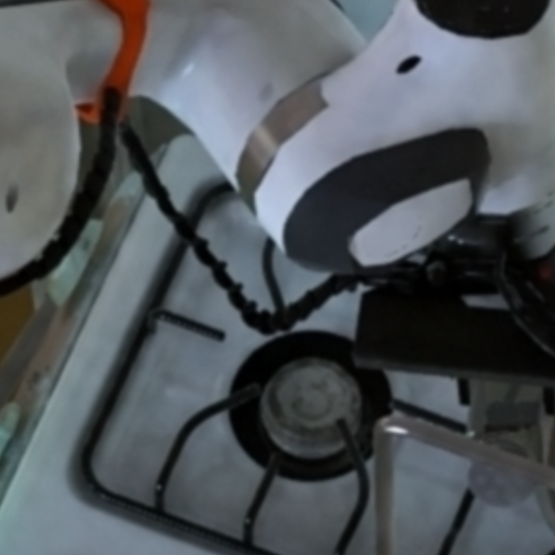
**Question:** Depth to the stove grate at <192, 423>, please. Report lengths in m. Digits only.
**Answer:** 2.33

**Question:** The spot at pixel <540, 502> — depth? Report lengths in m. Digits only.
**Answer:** 2.21

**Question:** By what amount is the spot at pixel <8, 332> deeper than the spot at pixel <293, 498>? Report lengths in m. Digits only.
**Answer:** 1.04

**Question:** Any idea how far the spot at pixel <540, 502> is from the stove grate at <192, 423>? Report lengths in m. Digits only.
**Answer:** 0.24

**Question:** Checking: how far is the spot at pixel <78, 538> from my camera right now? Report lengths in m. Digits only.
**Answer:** 2.33

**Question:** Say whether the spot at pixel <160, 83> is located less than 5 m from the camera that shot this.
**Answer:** yes

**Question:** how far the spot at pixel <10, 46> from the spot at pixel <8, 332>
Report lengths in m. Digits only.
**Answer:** 1.66

